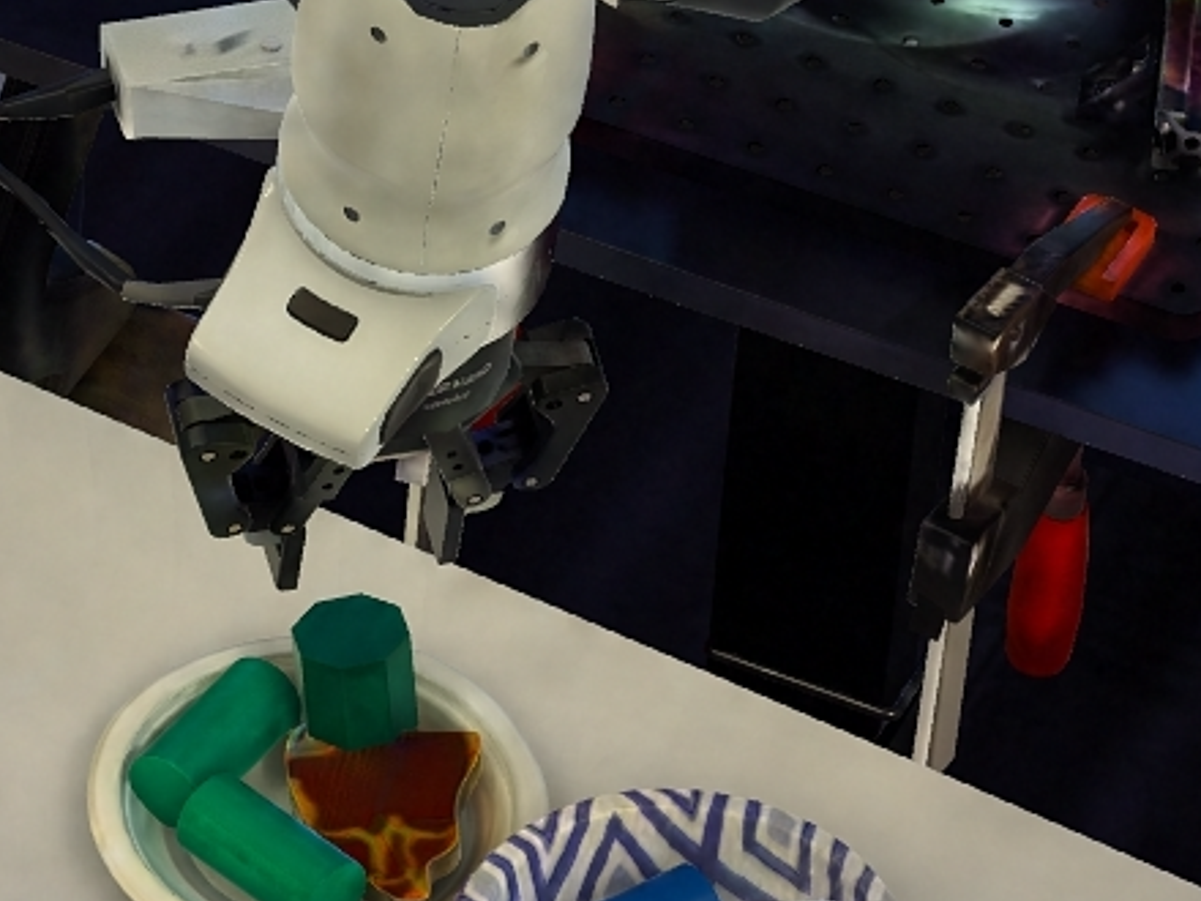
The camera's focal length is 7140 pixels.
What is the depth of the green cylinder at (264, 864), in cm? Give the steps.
Real size ≈ 2.9 cm
Opposite edges: (245, 892), (297, 819)
Size in the image = √((297 − 245)² + (892 − 819)²) = 90 px
Distance from the camera = focal length × real size ÷ size in the image = 7140 × 2.9 ÷ 90 = 230.1 cm
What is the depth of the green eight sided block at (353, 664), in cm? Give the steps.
Real size ≈ 5.2 cm
Opposite edges: (346, 595), (363, 747)
Size in the image = √((363 − 346)² + (747 − 595)²) = 153 px
Distance from the camera = focal length × real size ÷ size in the image = 7140 × 5.2 ÷ 153 = 242.7 cm
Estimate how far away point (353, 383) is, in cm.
211.9
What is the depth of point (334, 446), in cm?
212.0
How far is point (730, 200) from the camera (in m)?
2.397
